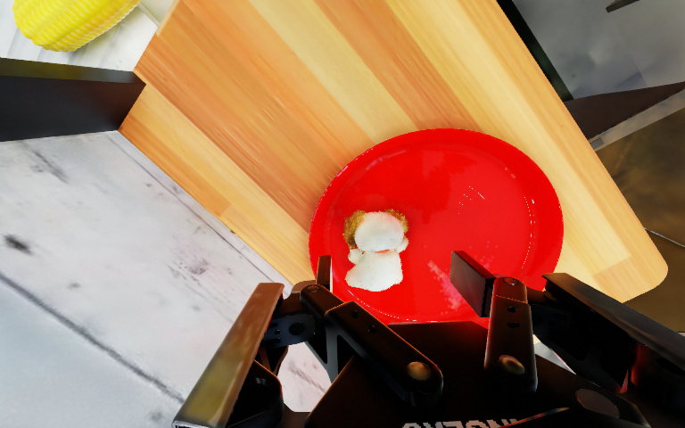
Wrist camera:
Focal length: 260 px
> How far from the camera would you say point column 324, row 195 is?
About 186 mm
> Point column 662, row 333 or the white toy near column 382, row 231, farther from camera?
The white toy near column 382, row 231
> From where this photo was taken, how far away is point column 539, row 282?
About 198 mm
